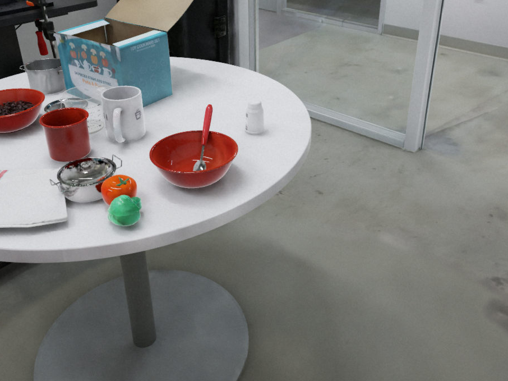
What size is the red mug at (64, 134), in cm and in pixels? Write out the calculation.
Real span ≈ 11.4 cm
Endpoints: (63, 108), (67, 162)
Span in pixels = √((67 − 63)² + (162 − 108)²) = 54 px
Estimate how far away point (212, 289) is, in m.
1.678
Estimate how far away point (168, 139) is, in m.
0.986
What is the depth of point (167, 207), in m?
0.874
